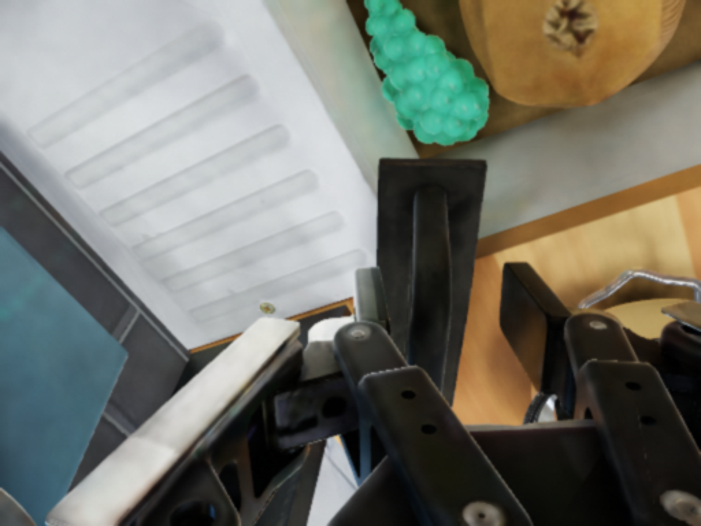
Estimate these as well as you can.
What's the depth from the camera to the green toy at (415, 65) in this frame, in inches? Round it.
9 in from the camera.
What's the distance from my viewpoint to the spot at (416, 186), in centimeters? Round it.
It's 18 cm away.
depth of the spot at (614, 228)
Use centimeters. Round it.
The camera is 19 cm from the spot at (614, 228).
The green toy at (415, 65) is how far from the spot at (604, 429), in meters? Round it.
Estimated: 0.19 m.
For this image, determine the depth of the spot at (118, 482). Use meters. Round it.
0.08 m or so.
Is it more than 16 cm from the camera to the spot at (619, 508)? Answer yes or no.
no
